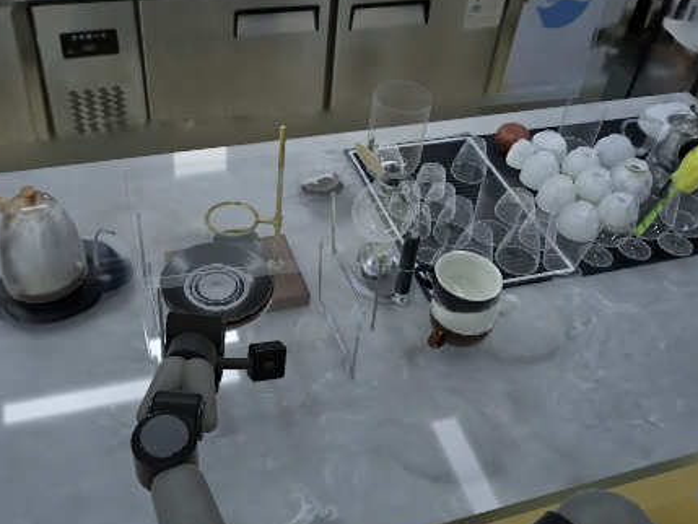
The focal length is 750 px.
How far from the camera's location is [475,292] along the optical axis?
3.969 ft

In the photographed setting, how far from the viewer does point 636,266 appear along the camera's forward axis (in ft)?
4.679

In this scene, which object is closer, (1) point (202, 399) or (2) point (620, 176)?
(1) point (202, 399)

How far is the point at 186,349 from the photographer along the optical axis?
83.0 cm

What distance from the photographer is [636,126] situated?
1.723 metres

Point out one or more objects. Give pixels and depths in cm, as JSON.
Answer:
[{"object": "cup", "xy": [453, 269], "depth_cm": 121.1}, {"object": "clear acrylic stand", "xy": [197, 235], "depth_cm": 95.8}, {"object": "drying mat", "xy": [617, 262], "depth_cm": 141.8}, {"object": "gooseneck kettle", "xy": [51, 259], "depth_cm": 111.5}, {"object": "glass", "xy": [560, 256], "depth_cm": 133.9}]

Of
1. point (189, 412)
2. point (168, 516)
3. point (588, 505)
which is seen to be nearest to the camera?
point (588, 505)

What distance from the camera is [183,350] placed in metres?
0.830

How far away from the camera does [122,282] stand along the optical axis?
123.8cm

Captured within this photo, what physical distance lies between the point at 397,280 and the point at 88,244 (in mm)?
534

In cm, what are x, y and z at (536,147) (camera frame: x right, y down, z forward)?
(39.6, -24.3, 161.9)

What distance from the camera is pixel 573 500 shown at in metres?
0.595

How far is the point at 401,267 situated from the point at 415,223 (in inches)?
3.53

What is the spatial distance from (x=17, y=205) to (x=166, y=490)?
591 mm

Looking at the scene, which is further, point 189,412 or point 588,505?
point 189,412

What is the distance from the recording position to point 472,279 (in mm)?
1215

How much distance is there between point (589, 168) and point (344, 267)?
69.8cm

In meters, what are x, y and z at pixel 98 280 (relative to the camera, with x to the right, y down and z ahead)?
(-0.412, 0.031, 1.220)
